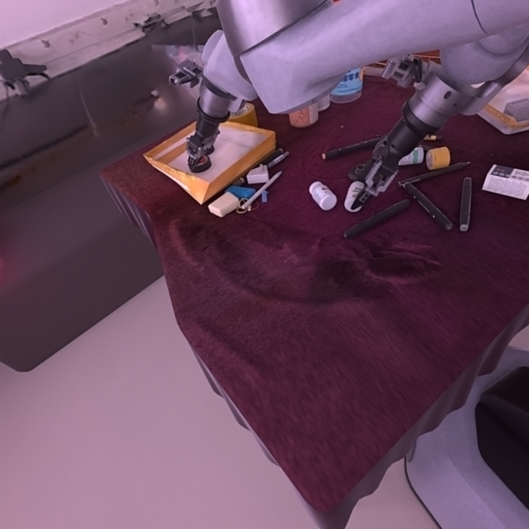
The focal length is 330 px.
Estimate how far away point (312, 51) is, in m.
0.24
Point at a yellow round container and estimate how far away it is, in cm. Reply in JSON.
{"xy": [435, 164], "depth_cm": 66.4}
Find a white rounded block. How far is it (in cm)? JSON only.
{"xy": [222, 206], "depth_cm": 70.7}
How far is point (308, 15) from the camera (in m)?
0.26
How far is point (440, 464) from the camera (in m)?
0.73
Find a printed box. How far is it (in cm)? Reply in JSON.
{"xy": [503, 183], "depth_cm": 58.8}
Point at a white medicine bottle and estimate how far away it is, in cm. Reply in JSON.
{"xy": [324, 194], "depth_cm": 64.7}
